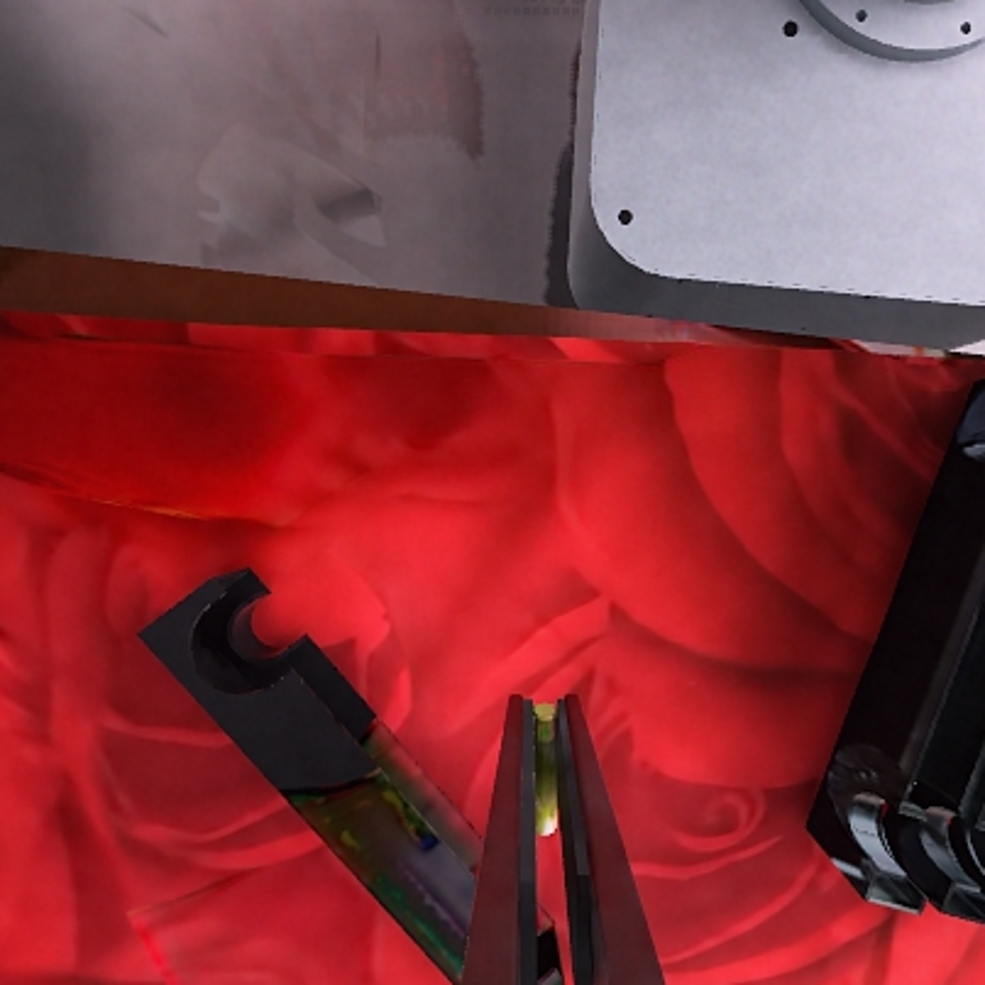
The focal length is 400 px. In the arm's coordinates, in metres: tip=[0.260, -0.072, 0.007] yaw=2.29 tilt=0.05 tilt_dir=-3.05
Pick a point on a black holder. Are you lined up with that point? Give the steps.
Black holder: pixel (365, 822)
Going straight down, the gripper lands at: (536, 672)
Gap right in the picture ≈ -0.062 m
Gap up in the picture ≈ -0.043 m
Picture right, in the arm's axes = (cos(yaw), sin(yaw)) = (cos(2.29), sin(2.29)) = (-0.659, 0.752)
Picture up, in the arm's axes = (-sin(yaw), cos(yaw)) = (-0.752, -0.659)
Move = gap right · picture right + gap up · picture up = -0.062 · (-0.659, 0.752) + (-0.043) · (-0.752, -0.659) = (0.073, -0.018) m
Goal = tip + move = (0.260, -0.072) + (0.073, -0.018) = (0.333, -0.090) m
Distance to move = √(0.073² + (-0.018)²) = 0.075 m
Lined up (within 0.02 m)? 0.075 ≥ 0.02, so no
